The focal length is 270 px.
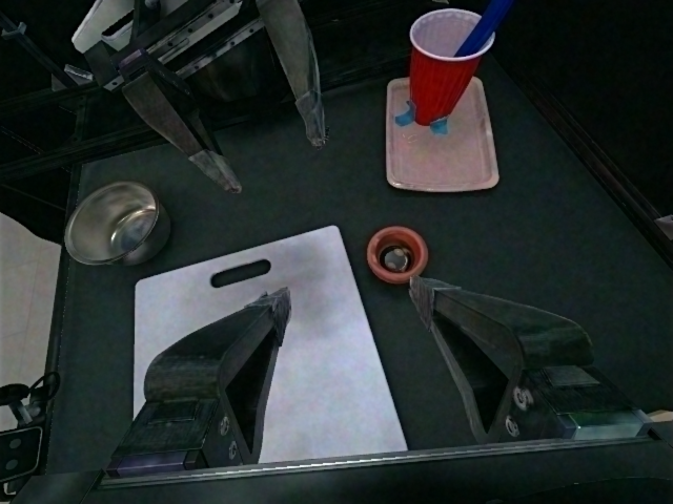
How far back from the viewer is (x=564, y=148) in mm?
383

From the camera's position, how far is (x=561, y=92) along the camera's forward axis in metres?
0.401

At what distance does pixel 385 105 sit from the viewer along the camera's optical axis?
44.5 centimetres

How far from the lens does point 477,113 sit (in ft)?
1.354

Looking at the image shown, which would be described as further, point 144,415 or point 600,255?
point 600,255

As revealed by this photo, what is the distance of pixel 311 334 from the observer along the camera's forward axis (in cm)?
30.9

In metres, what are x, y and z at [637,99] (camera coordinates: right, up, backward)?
(0.348, 0.177, -0.312)

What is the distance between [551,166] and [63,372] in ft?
2.232

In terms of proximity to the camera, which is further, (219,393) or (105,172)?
(105,172)

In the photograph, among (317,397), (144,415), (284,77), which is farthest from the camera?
(284,77)

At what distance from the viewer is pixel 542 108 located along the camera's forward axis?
406mm

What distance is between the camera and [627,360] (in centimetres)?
27.8

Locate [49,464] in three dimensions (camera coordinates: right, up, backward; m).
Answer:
(-0.307, -0.228, -0.289)

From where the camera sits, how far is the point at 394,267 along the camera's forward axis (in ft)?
1.077

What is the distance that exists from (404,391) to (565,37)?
0.508 metres

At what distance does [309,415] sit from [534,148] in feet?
1.501

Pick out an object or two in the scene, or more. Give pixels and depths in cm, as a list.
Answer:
- silver metal bowl (119, 223): 39.4 cm
- pale pinkish tray (426, 135): 40.9 cm
